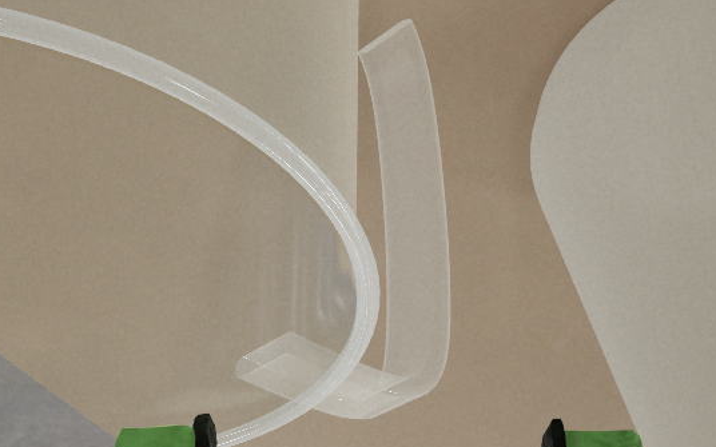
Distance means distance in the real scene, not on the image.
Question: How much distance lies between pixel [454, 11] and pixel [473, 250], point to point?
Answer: 8.9 cm.

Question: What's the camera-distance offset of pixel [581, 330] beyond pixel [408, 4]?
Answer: 10.7 cm.

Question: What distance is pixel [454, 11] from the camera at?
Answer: 26.2 cm.

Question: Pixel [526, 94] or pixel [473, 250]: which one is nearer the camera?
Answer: Pixel [526, 94].

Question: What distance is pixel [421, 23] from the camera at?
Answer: 26.5 cm.

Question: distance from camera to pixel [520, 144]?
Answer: 29.8 cm.

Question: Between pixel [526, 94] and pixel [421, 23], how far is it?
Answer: 3.3 cm.

